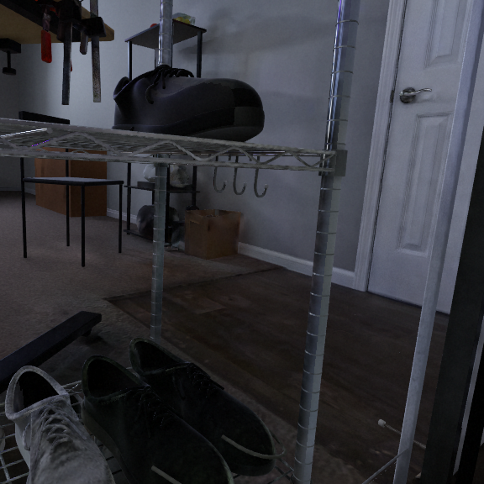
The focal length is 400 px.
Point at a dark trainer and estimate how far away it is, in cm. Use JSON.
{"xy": [164, 437], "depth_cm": 50.2}
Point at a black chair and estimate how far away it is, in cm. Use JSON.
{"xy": [73, 181], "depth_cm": 205.2}
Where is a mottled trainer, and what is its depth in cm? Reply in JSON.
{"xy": [46, 407], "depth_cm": 50.1}
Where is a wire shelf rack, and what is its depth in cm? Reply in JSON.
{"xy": [16, 128], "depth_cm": 31.0}
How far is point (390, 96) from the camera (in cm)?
176.1
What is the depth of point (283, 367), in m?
1.151
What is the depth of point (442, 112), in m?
1.614
